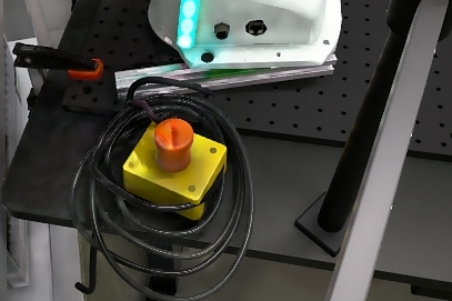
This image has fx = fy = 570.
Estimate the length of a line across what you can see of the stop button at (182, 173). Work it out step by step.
Physical span ~ 8.4 cm
Edges: (136, 145), (208, 189)
Span in the image = sqrt((208 - 136)**2 + (189 - 145)**2) = 84 px
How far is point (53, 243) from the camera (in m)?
1.489
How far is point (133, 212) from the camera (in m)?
0.587
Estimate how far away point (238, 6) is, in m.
0.584
